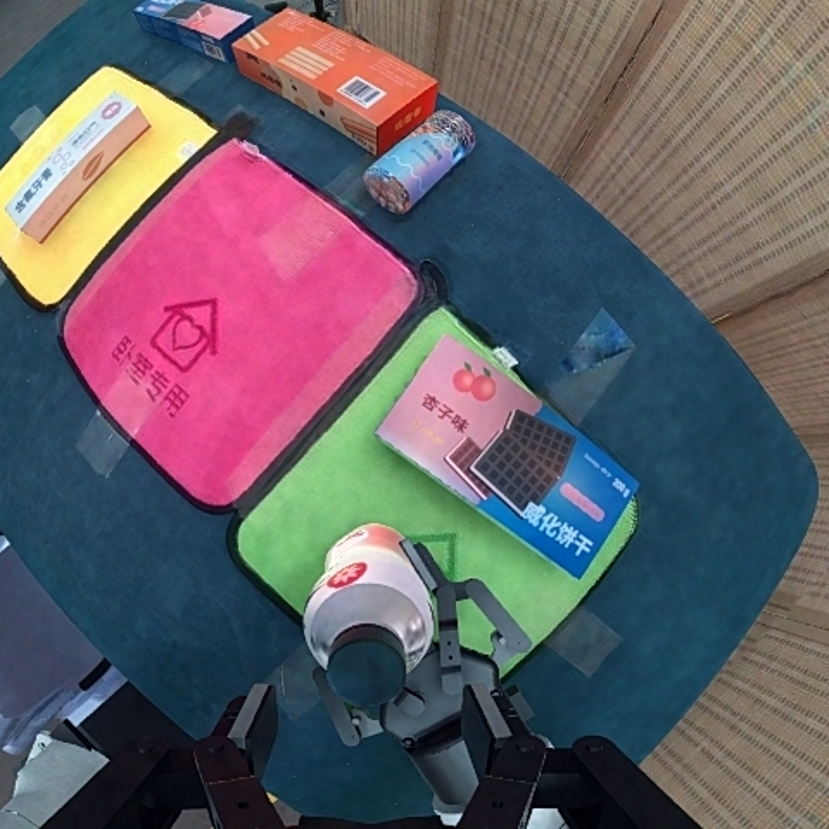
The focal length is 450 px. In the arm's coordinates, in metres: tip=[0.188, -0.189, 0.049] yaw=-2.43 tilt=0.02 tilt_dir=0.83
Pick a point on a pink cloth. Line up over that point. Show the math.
Pink cloth: at (223, 334)
Going straight down, the gripper lands at: (370, 688)
Error right in the image ≈ -0.139 m
Error up in the image ≈ 0.196 m
Image right, in the arm's axes = (cos(yaw), sin(yaw)) = (cos(-2.43), sin(-2.43)) = (-0.757, -0.653)
Image up, in the arm's axes = (-sin(yaw), cos(yaw)) = (0.653, -0.757)
Move = error right × image right + error up × image up = -0.139 × (-0.757, -0.653) + 0.196 × (0.653, -0.757) = (0.233, -0.058) m
Target = tip + move = (0.188, -0.189) + (0.233, -0.058) = (0.421, -0.247) m
Distance to move = √(0.233² + (-0.058)²) = 0.240 m
Already lined up (within 0.02 m)? 0.240 ≥ 0.02, so no
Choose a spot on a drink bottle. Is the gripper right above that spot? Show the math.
Drink bottle: at (377, 567)
Going straight down, the gripper lands at: (370, 688)
Error right in the image ≈ 0.002 m
Error up in the image ≈ 0.036 m
Image right, in the arm's axes = (cos(yaw), sin(yaw)) = (cos(-2.43), sin(-2.43)) = (-0.757, -0.653)
Image up, in the arm's axes = (-sin(yaw), cos(yaw)) = (0.653, -0.757)
Move = error right × image right + error up × image up = 0.002 × (-0.757, -0.653) + 0.036 × (0.653, -0.757) = (0.022, -0.029) m
Target = tip + move = (0.188, -0.189) + (0.022, -0.029) = (0.210, -0.218) m
Distance to move = √(0.022² + (-0.029)²) = 0.036 m
Lined up (within 0.02 m)? 0.036 ≥ 0.02, so no
